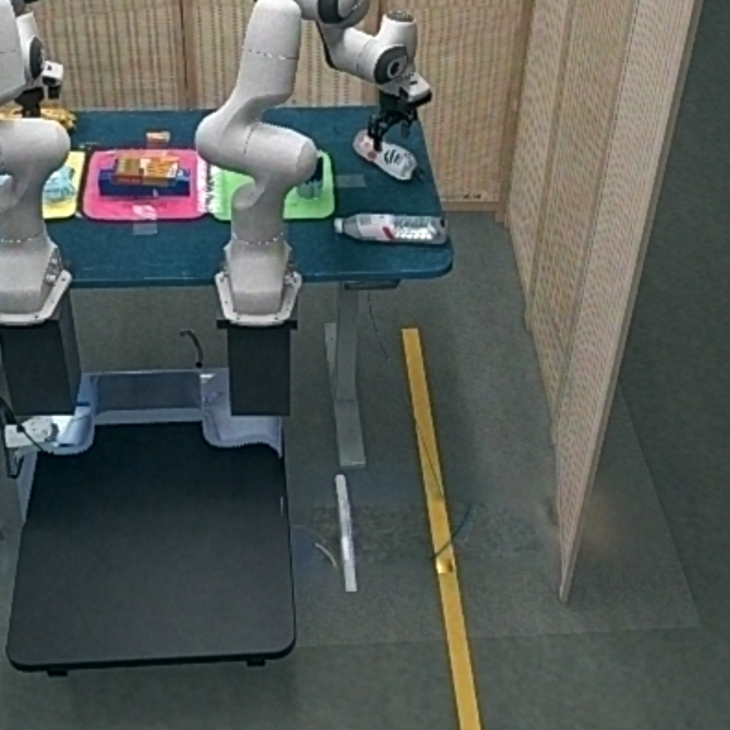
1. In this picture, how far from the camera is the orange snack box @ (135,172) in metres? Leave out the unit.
3.06
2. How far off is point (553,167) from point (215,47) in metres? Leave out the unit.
1.02
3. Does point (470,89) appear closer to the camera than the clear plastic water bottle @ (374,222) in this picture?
No
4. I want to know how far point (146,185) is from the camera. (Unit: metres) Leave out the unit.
3.10
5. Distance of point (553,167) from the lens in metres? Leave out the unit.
3.53
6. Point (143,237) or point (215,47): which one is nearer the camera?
point (143,237)
